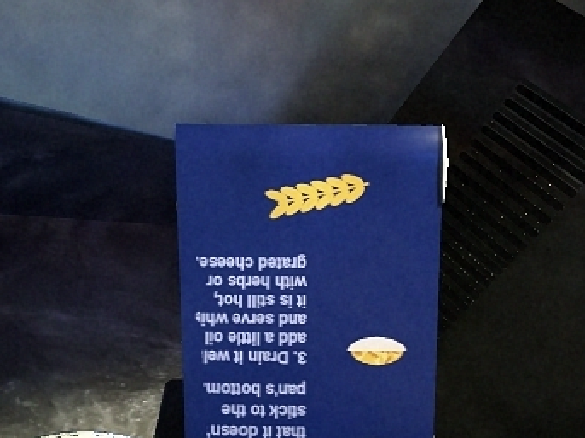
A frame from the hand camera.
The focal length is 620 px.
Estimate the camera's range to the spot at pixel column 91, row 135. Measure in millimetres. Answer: 544 millimetres
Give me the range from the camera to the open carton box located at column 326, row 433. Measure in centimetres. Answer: 10 centimetres
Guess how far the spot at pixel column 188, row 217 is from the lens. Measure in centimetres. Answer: 10 centimetres
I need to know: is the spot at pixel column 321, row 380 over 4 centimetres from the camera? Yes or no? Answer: yes
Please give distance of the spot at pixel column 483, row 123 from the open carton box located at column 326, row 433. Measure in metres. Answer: 0.53 metres
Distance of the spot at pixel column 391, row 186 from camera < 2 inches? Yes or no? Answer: no
